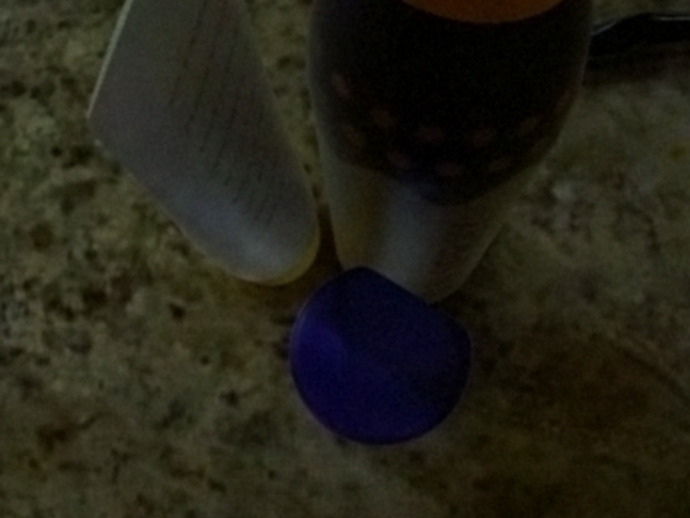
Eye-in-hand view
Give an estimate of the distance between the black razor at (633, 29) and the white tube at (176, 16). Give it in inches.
Approximately 8.6 inches.
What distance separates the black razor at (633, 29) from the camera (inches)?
Its depth is about 10.5 inches.
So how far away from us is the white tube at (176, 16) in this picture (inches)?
4.4 inches, roughly.
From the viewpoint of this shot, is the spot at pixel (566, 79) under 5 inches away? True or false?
True
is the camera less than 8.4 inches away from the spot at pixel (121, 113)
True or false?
True
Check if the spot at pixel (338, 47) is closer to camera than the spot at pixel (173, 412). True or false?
True
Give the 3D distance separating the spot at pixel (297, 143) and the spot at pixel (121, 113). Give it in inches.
The distance is about 6.5 inches.
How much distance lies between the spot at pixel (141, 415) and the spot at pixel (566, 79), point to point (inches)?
About 7.6 inches, straight-line.
